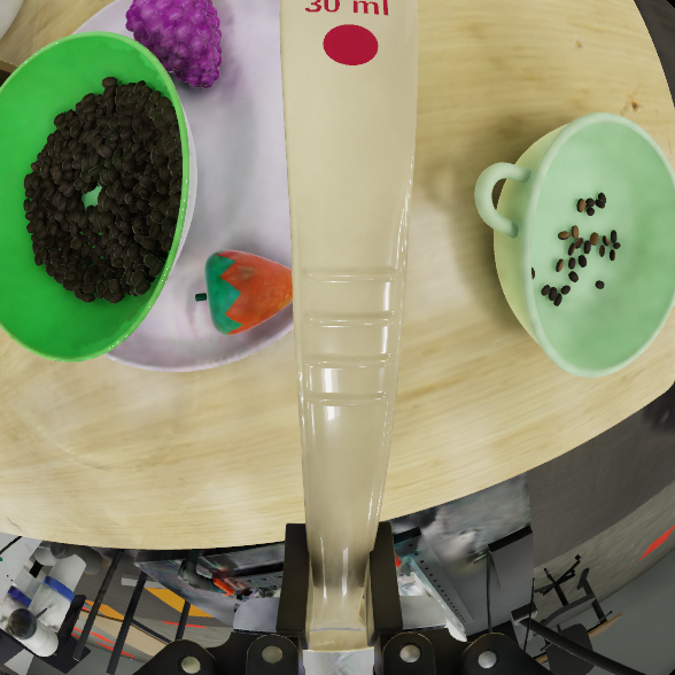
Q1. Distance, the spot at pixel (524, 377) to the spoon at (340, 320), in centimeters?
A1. 21.5

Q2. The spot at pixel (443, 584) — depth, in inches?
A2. 14.6

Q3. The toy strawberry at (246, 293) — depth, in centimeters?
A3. 14.5

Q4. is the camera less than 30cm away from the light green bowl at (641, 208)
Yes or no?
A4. Yes

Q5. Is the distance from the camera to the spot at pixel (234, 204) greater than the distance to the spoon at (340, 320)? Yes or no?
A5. Yes

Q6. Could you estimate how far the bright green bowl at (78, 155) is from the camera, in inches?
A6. 4.9

